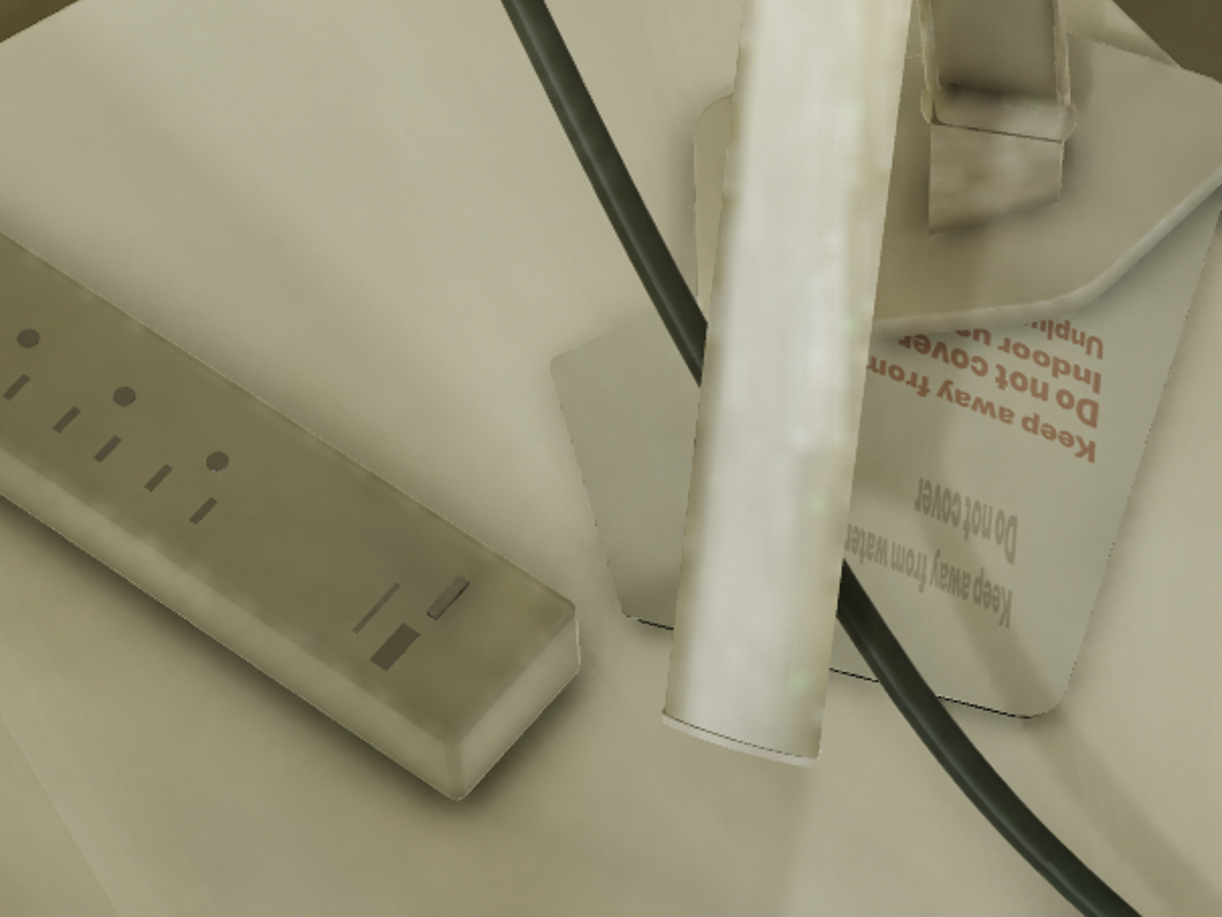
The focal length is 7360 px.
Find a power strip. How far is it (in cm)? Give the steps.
Position in the image: (233, 519)
Edges: (97, 560), (221, 374)
Size in the image = sqrt((221 - 97)^2 + (560 - 374)^2) = 224 px
Real size ≈ 5.1 cm
Distance = focal length * real size / size in the image = 7360 * 5.1 / 224 = 167.6 cm
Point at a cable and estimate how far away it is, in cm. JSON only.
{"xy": [690, 316], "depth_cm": 157.8}
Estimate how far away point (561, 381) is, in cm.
171.2
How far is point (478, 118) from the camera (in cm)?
176.1
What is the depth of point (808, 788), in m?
1.648
